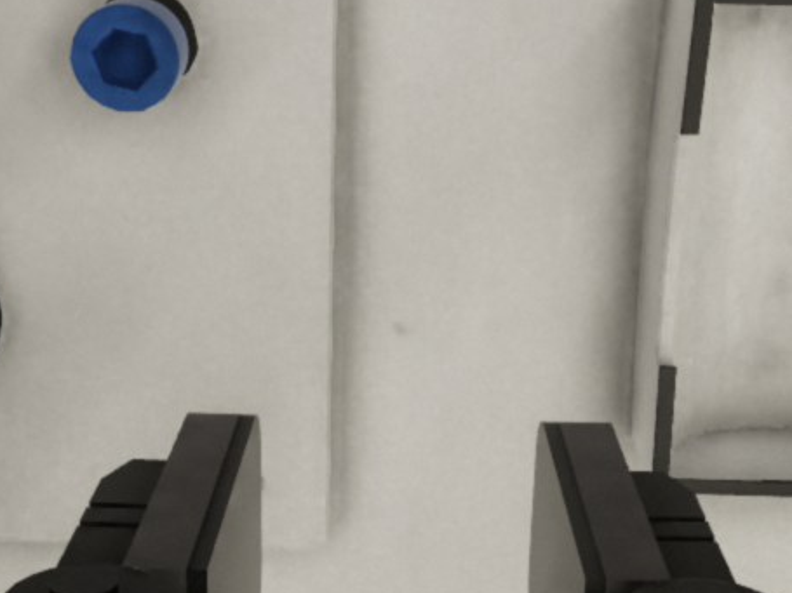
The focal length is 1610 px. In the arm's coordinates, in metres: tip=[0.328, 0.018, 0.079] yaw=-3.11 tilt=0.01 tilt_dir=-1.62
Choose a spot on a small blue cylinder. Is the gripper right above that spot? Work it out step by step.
Small blue cylinder: pixel (129, 75)
Where the gripper would land: (399, 305)
Error right in the picture: about -0.033 m
Error up in the picture: about 0.034 m
Picture right, in the arm's axes = (cos(yaw), sin(yaw)) = (cos(-3.11), sin(-3.11)) = (-1.000, -0.032)
Picture up, in the arm's axes = (-sin(yaw), cos(yaw)) = (0.032, -1.000)
Move = error right * picture right + error up * picture up = -0.033 * (-1.000, -0.032) + 0.034 * (0.032, -1.000) = (0.034, -0.033) m
New position = tip + move = (0.328, 0.018) + (0.034, -0.033) = (0.362, -0.015) m
Length of the move = sqrt(0.034^2 + (-0.033)^2) = 0.047 m
Lined up (within 0.02 m)? 0.047 >= 0.02, so no
